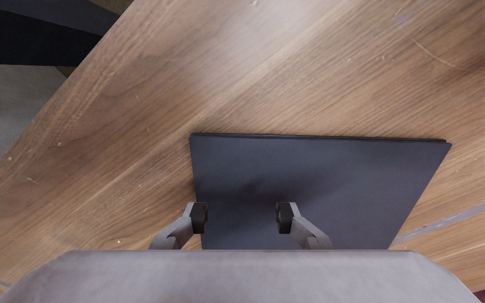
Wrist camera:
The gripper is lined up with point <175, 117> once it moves 8 cm to the left and 6 cm up.
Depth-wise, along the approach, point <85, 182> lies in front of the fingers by 9 cm.
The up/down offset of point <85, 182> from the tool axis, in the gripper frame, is 4 cm down.
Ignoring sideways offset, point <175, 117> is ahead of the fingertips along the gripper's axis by 8 cm.
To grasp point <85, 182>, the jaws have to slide left.
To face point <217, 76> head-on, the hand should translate 3 cm to the left and 10 cm up.
